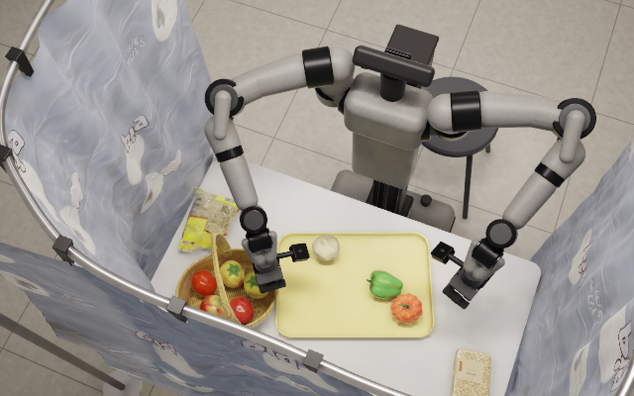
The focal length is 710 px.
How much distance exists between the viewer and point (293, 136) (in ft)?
9.818

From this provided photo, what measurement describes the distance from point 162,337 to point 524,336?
98.3 centimetres

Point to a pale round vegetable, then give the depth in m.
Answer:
[321,247], 1.923 m

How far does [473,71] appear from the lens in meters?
3.090

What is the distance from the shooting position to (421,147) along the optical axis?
2.949m

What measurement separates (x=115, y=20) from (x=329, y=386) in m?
0.880

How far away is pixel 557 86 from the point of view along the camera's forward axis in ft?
9.985

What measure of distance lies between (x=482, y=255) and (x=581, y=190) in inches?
58.18

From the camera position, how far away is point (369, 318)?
1906 mm

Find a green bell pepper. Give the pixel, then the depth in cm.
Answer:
(381, 285), 188.6 cm

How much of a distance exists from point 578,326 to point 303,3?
2286 mm

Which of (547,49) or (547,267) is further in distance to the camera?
(547,49)

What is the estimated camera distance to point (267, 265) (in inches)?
67.28

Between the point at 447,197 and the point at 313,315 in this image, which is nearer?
the point at 313,315

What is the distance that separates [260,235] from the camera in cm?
165.3

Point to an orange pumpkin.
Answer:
(401, 304)

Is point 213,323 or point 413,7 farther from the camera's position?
point 413,7

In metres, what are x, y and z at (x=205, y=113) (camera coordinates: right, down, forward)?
(-0.312, -0.237, 1.975)

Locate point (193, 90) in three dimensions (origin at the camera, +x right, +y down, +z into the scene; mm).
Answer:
(-326, -284, 1863)

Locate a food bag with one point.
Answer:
(207, 215)

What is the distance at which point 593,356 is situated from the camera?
3.820ft
